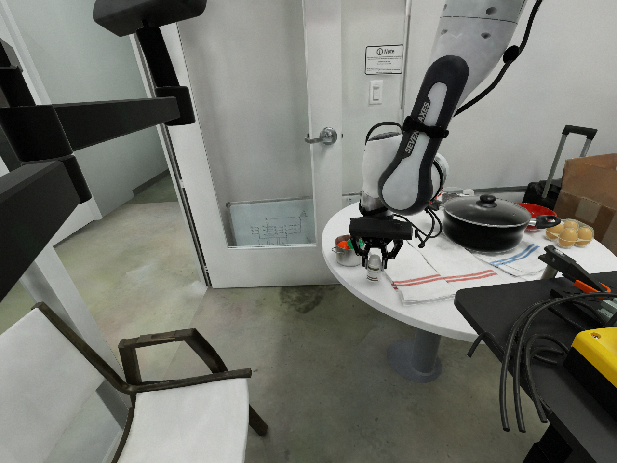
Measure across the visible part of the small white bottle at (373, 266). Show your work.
Real size ≈ 7.8 cm
Opposite edges: (373, 254), (373, 282)
Size in pixels = 282 − 254 = 28 px
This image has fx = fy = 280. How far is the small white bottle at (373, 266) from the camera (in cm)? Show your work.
Distance = focal length × real size ÷ size in pixels = 280 × 7.8 ÷ 28 = 78.0 cm
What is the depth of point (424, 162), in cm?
45.8
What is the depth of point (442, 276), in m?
0.783
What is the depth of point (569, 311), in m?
0.410
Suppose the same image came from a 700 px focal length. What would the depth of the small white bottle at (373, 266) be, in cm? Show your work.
Distance = focal length × real size ÷ size in pixels = 700 × 7.8 ÷ 28 = 195.0 cm
